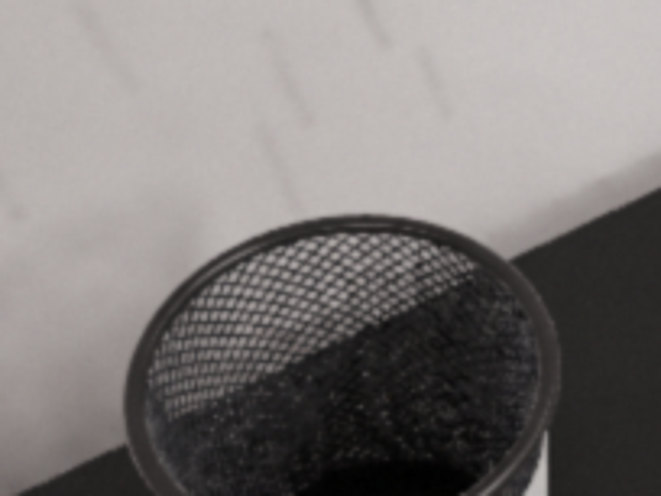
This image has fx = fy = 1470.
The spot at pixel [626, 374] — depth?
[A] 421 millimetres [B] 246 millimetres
A
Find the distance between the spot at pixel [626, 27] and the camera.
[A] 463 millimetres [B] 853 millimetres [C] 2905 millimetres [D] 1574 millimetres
A
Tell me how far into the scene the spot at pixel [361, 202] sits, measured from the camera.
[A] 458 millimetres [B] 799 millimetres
A
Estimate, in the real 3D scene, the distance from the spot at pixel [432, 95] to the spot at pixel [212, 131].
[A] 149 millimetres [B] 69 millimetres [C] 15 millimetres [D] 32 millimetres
B
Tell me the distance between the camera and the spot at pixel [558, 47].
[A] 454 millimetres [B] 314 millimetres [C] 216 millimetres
A
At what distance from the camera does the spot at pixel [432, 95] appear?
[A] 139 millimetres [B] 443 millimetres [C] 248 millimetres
B
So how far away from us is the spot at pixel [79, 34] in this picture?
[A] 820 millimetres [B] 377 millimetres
B
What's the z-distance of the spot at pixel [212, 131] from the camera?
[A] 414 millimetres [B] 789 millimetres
A
